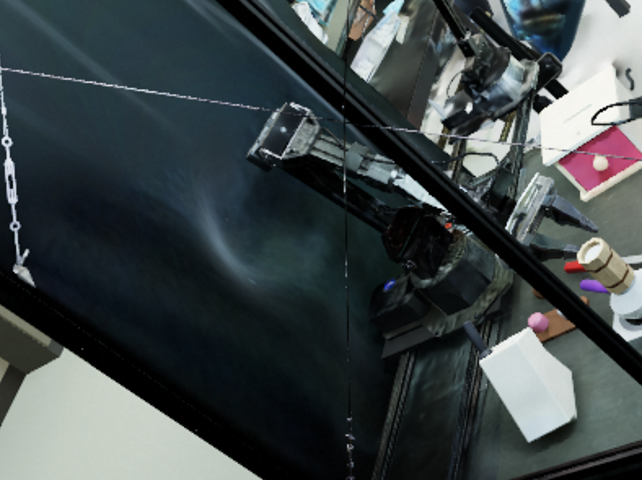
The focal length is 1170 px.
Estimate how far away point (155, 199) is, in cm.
175.4
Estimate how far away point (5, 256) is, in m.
1.526
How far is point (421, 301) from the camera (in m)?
2.022
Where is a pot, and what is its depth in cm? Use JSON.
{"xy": [626, 305], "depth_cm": 162.5}
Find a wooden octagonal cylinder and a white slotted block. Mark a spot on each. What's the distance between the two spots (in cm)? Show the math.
Wooden octagonal cylinder: at (620, 277), depth ~ 160.5 cm
White slotted block: at (546, 405), depth ~ 163.4 cm
Gap across the image ~ 20.5 cm
Depth gap = 163.4 - 160.5 = 2.9 cm
Total distance = sqrt(gap across the image**2 + depth gap**2) = sqrt(20.5**2 + 2.9**2) = 20.7 cm
